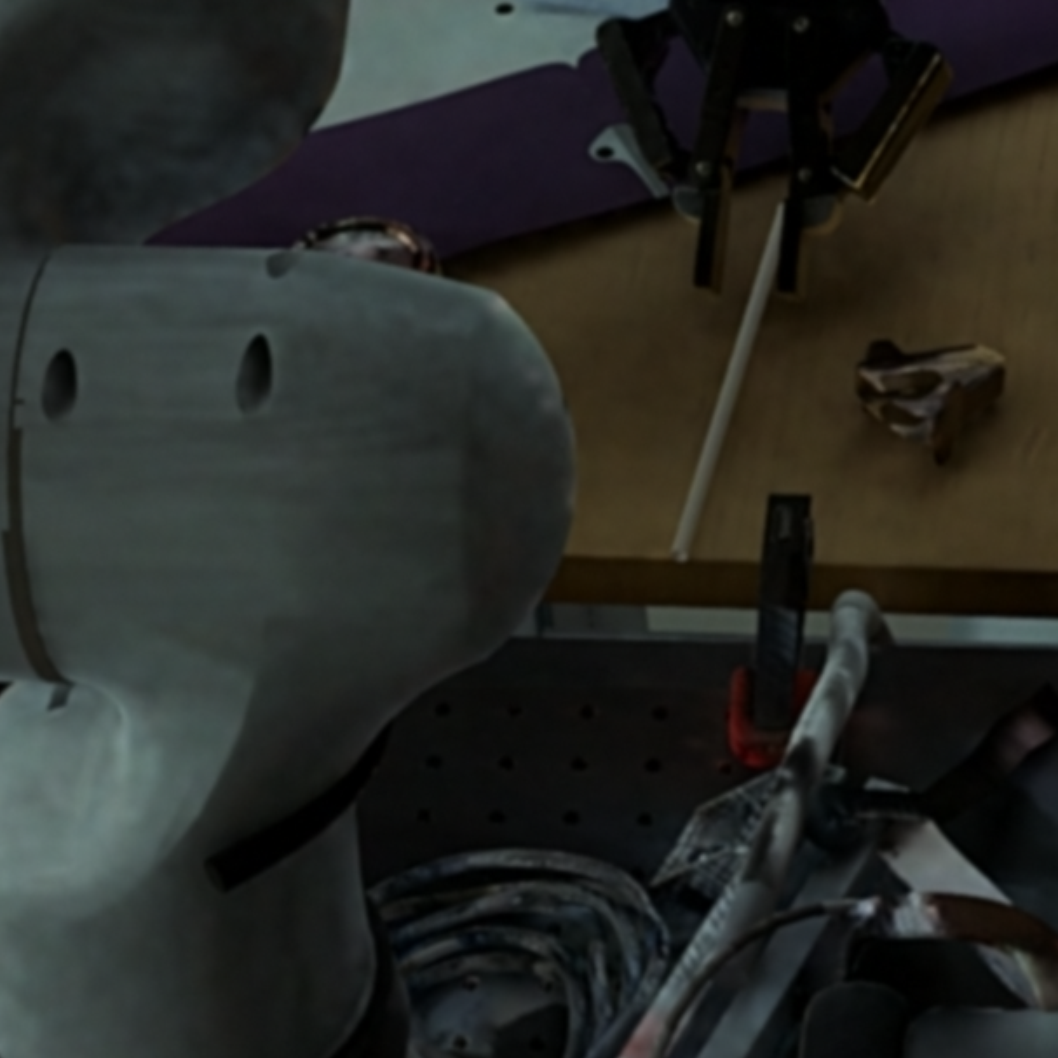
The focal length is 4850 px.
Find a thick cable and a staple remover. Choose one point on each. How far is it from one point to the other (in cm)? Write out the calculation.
Thick cable: at (849, 630), depth ≈ 169.3 cm
Staple remover: at (971, 389), depth ≈ 179.5 cm
Difference in the image plane ≈ 10.3 cm
Depth difference = 179.5 - 169.3 = 10.2 cm
Distance = √(difference in the image plane² + depth difference²) = √(10.3² + 10.2²) = 14.5 cm
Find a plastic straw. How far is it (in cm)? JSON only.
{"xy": [739, 365], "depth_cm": 182.9}
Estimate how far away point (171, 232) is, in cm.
188.9
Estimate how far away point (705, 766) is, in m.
1.670
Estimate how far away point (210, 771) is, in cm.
122.6
